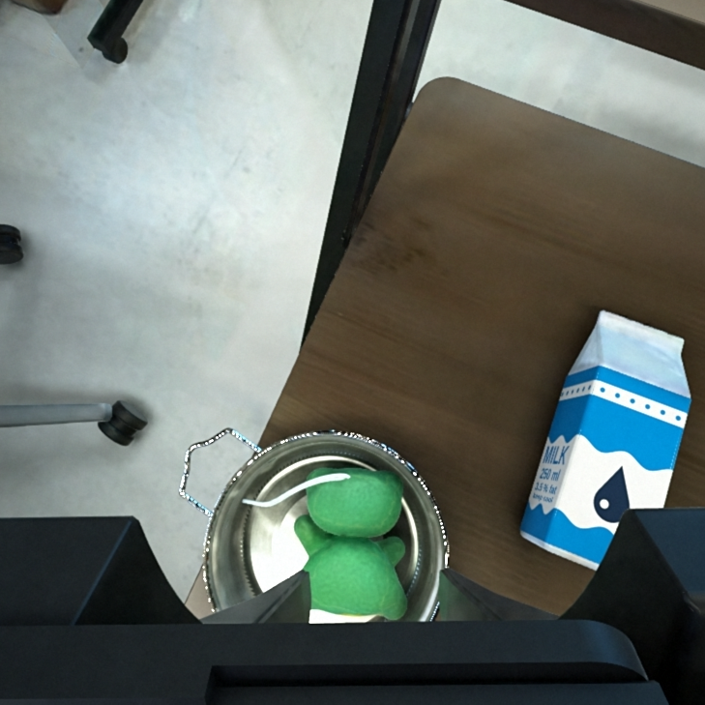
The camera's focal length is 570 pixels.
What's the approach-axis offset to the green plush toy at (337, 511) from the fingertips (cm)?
That'd be 6.6 cm.
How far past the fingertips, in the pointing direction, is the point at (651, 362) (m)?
Around 0.104 m forward.
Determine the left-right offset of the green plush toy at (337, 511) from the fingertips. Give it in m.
Probably 0.013 m left.
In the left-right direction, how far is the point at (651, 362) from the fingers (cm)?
Around 12.0 cm right.
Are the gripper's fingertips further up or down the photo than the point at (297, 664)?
The gripper's fingertips are further up in the photo.
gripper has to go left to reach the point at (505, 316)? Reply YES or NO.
NO
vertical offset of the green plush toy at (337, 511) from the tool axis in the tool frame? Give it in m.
Move 0.040 m down.
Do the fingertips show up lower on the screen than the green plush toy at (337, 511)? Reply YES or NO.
YES.
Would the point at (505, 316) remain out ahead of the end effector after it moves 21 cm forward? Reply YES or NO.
NO
